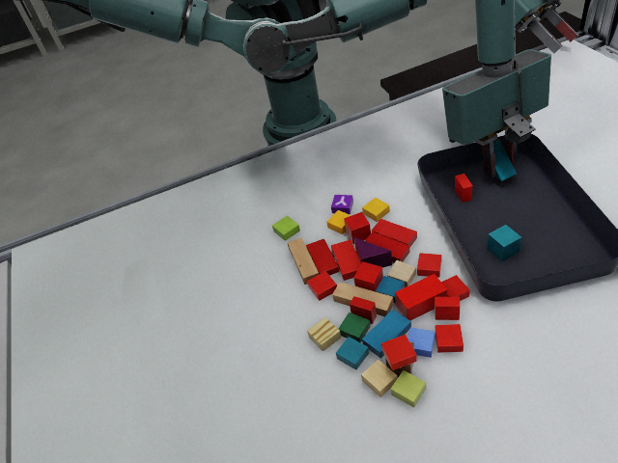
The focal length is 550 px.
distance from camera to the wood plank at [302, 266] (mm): 752
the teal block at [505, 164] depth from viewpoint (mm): 812
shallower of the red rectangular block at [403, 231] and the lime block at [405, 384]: lime block
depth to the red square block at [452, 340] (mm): 636
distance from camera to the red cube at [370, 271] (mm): 708
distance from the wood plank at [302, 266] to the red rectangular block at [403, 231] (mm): 150
